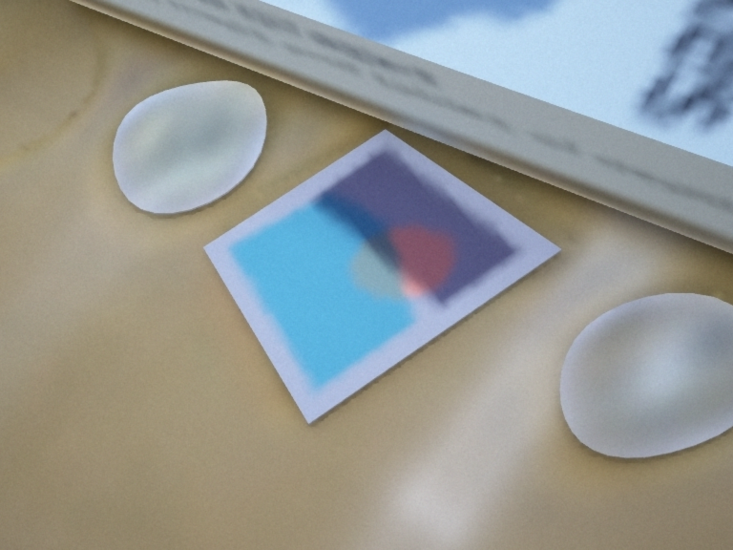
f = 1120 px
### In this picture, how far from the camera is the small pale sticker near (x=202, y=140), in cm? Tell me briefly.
It's 28.6 cm away.

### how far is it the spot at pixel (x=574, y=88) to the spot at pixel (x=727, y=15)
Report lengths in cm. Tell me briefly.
Approximately 3.5 cm.

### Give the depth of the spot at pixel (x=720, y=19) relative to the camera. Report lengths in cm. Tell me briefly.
I'd say 23.0 cm.

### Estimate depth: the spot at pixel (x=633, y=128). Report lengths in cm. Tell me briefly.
The camera is 22.3 cm from the spot at pixel (x=633, y=128).

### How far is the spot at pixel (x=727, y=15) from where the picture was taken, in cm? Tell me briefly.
I'd say 23.0 cm.

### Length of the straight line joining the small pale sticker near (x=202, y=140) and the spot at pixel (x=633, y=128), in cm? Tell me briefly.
Roughly 11.4 cm.

